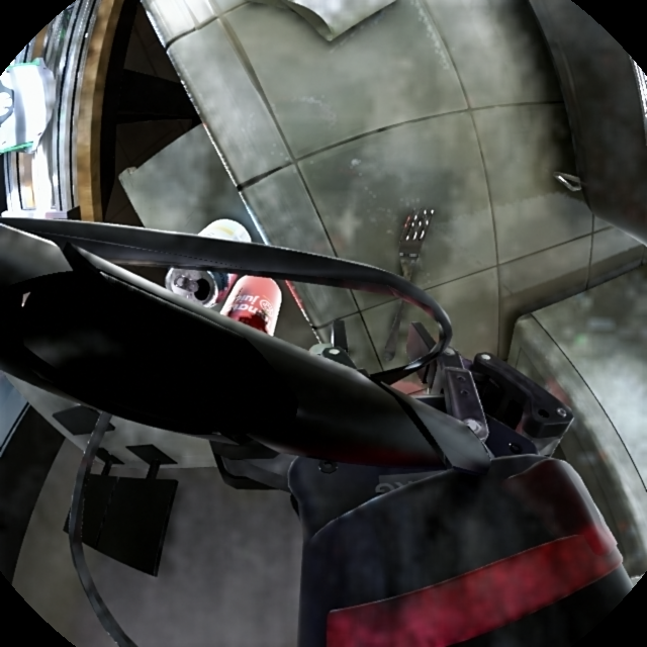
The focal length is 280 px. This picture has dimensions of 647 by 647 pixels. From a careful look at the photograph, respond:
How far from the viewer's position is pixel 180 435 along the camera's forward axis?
0.79 metres

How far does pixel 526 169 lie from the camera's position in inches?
7.27

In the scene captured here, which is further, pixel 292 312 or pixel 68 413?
pixel 68 413

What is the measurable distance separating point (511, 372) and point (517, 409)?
20 mm

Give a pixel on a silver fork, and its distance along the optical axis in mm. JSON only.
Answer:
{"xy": [409, 255], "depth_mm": 240}

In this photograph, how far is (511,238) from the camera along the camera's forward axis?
227mm

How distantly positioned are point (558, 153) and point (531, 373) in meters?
0.23

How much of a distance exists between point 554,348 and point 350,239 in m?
0.23

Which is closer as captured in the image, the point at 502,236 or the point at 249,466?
the point at 249,466

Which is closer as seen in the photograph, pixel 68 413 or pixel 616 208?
pixel 616 208

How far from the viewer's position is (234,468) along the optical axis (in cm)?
7.8

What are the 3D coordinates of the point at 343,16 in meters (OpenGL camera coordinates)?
(0.013, 0.204, -0.105)

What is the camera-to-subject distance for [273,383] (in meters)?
0.02

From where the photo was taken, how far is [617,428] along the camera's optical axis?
4.86 inches

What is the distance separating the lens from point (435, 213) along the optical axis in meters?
0.22

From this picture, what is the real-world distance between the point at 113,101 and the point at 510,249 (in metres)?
0.69

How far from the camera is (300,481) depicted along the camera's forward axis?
0.214ft

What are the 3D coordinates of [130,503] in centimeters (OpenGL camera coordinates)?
(-73.3, -68.7, -73.3)
